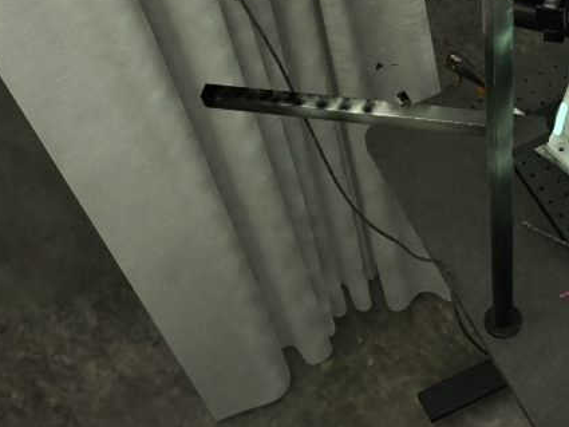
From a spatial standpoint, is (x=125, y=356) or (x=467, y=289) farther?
(x=125, y=356)

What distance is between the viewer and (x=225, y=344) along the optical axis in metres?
2.200

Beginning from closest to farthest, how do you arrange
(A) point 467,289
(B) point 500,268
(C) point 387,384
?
(B) point 500,268 → (A) point 467,289 → (C) point 387,384

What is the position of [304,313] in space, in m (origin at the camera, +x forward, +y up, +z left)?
(2.278, -0.209, -0.042)

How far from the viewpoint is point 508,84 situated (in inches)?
40.62

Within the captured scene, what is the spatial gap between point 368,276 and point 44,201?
88.9cm

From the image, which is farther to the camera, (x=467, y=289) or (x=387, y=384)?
(x=387, y=384)

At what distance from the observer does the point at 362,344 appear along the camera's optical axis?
2.527 metres

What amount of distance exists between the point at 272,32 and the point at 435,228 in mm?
427

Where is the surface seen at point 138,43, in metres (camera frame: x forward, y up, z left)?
(1.511, 0.232, 0.199)

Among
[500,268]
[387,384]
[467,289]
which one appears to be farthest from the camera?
[387,384]

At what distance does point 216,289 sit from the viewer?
6.679 feet

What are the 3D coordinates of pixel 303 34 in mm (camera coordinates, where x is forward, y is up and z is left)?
(1769, 287, -30)

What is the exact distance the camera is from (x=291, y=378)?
2510mm

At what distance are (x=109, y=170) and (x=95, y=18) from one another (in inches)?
11.77

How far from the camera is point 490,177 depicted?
116.6 centimetres

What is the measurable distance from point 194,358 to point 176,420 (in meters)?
0.357

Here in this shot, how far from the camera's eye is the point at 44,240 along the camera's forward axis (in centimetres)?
280.1

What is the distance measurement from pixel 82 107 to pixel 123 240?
0.324 meters

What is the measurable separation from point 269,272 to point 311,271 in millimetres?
116

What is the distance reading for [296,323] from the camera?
2.308 metres

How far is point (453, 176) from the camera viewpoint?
1.598m
